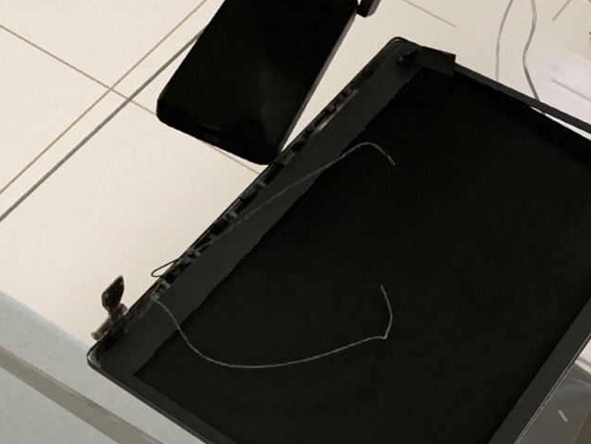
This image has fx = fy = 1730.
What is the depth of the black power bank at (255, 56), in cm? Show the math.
True size ~ 8.3 cm
Edge pixels: (204, 28), (315, 90)
Apparent size = sqrt((315 - 204)**2 + (90 - 28)**2) = 127 px
Depth = focal length * true size / apparent size = 1730 * 8.3 / 127 = 113.1 cm
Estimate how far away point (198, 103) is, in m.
1.07
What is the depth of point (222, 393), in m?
0.94
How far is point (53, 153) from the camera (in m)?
2.21
